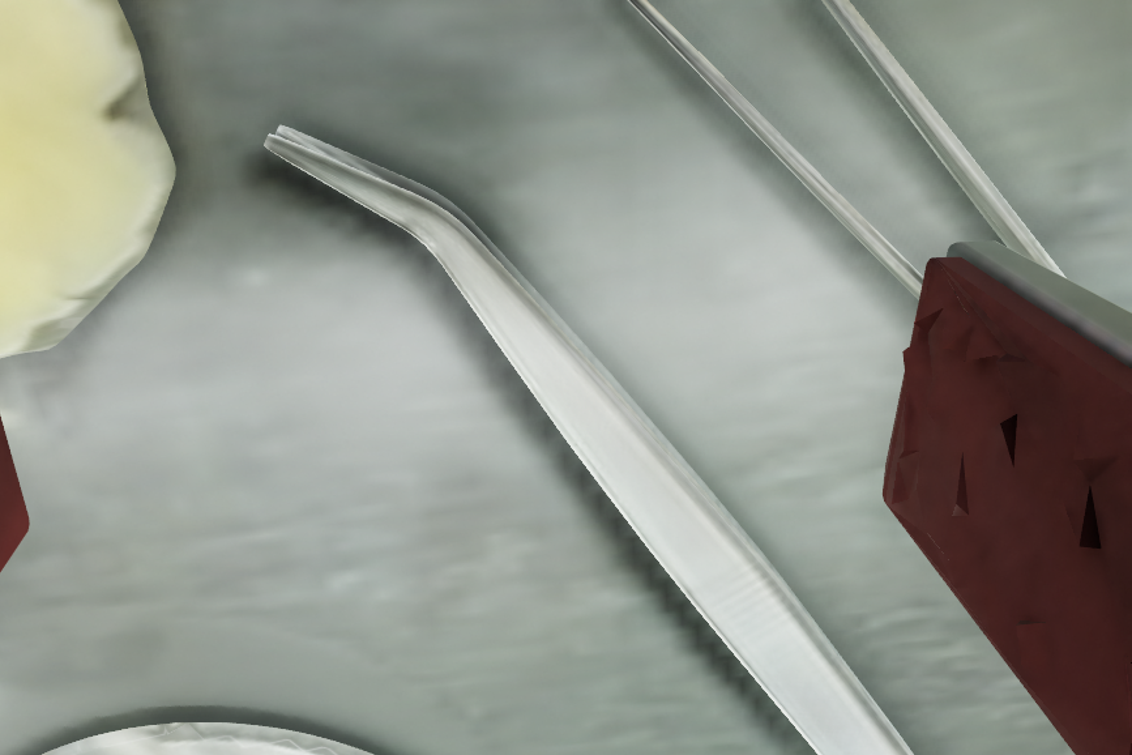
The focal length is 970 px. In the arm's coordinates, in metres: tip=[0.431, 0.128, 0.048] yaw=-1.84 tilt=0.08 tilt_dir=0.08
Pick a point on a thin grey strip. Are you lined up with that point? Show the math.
Thin grey strip: at (889, 79)
Spot straight below the gripper: (453, 287)
Offset right in the image ~ 0.043 m
Offset up in the image ~ 0.021 m
Image right, in the arm's axes = (cos(yaw), sin(yaw)) = (cos(-1.84), sin(-1.84)) = (-0.266, -0.964)
Image up, in the arm's axes = (-sin(yaw), cos(yaw)) = (0.964, -0.266)
Move = offset right * image right + offset up * image up = 0.043 * (-0.266, -0.964) + 0.021 * (0.964, -0.266) = (0.009, -0.047) m
New position = tip + move = (0.431, 0.128) + (0.009, -0.047) = (0.440, 0.081) m
Distance to move = sqrt(0.009**2 + (-0.047)**2) = 0.048 m
Lined up (within 0.02 m)? 0.048 >= 0.02, so no
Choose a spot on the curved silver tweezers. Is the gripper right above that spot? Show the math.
Curved silver tweezers: at (644, 468)
Spot straight below the gripper: (453, 287)
Offset right in the image ~ 0.021 m
Offset up in the image ~ -0.019 m
Image right, in the arm's axes = (cos(yaw), sin(yaw)) = (cos(-1.84), sin(-1.84)) = (-0.266, -0.964)
Image up, in the arm's axes = (-sin(yaw), cos(yaw)) = (0.964, -0.266)
Move = offset right * image right + offset up * image up = 0.021 * (-0.266, -0.964) + (-0.019) * (0.964, -0.266) = (-0.024, -0.015) m
New position = tip + move = (0.431, 0.128) + (-0.024, -0.015) = (0.407, 0.113) m
Distance to move = sqrt((-0.024)**2 + (-0.015)**2) = 0.028 m
Lined up (within 0.02 m)? 0.028 >= 0.02, so no
